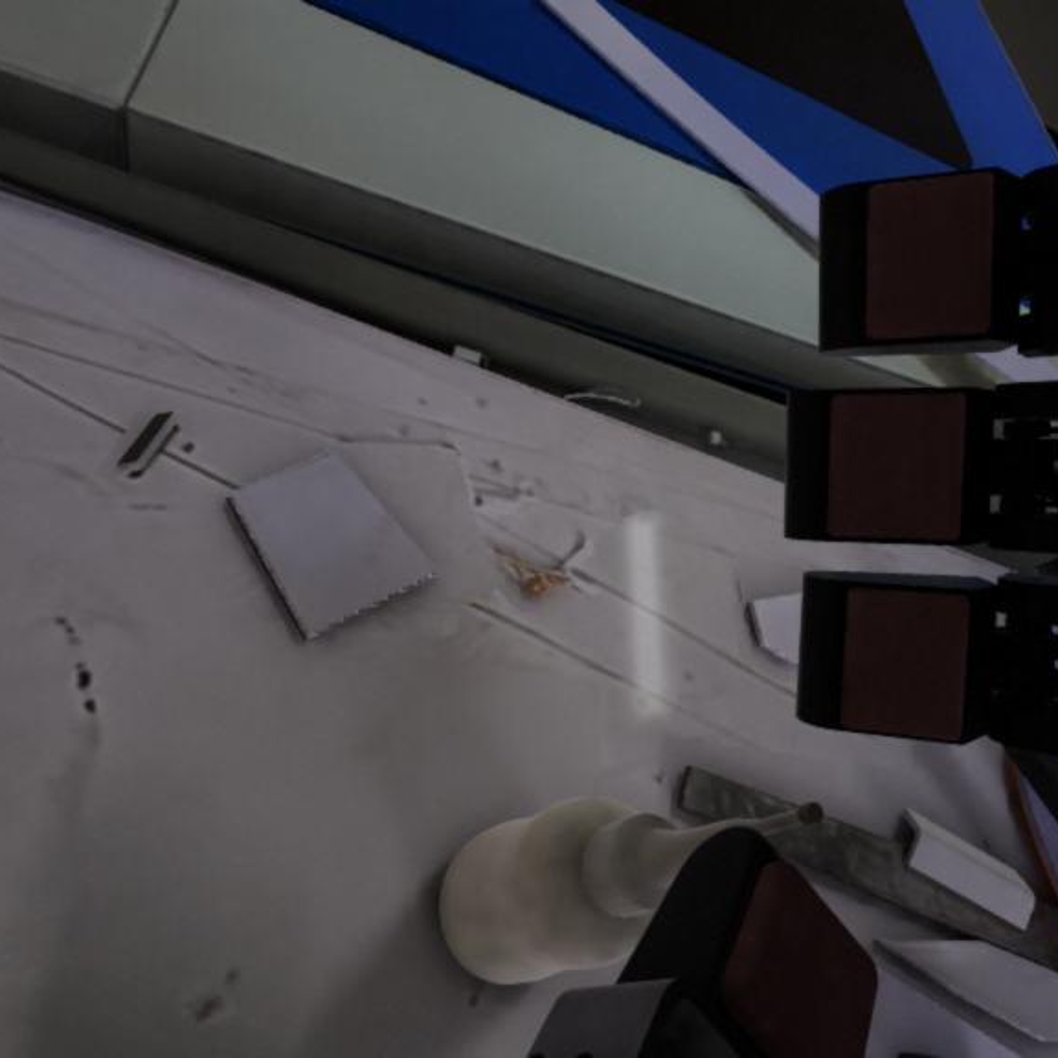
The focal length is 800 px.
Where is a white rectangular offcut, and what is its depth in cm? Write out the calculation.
Location: (360, 562)
Opposite edges: (293, 464), (372, 607)
Span in the image = √((372 − 293)² + (607 − 464)²) = 163 px
True span ≈ 5.2 cm
Depth = focal length × true span / span in the image = 800 × 5.2 / 163 = 25.5 cm
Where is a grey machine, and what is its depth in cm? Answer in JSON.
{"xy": [651, 384], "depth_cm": 32.6}
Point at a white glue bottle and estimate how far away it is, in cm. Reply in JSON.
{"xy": [522, 930], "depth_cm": 16.7}
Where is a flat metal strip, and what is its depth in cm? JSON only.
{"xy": [853, 862], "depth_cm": 26.6}
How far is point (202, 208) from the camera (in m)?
0.26
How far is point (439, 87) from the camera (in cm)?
47.2
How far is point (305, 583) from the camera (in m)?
0.23
